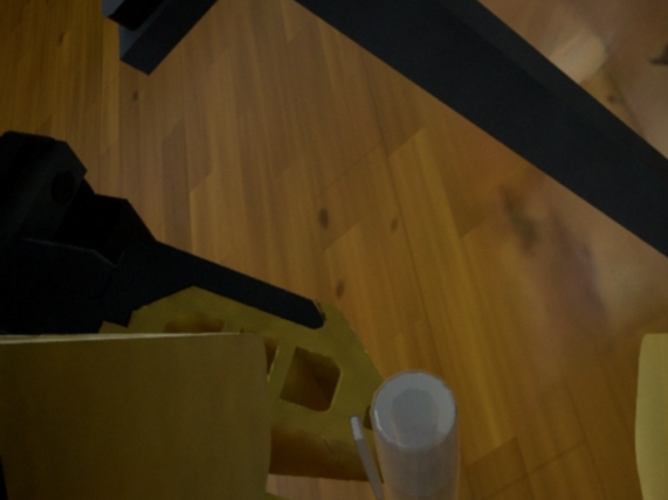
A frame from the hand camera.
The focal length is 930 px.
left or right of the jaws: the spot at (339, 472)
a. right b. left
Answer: b
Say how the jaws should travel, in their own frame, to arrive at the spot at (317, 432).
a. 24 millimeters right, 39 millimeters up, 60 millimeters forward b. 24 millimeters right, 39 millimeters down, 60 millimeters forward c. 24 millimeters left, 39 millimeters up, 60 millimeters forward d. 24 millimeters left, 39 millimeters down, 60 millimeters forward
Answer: d
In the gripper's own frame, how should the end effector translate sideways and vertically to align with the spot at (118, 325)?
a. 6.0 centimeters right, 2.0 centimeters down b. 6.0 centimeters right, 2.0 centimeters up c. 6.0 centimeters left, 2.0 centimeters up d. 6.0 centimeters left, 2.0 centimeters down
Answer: d
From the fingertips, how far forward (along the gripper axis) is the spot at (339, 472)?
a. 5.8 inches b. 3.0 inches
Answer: b
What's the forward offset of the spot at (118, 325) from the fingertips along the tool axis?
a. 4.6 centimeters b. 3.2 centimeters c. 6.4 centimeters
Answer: c
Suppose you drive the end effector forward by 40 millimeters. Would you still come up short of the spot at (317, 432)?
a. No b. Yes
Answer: b
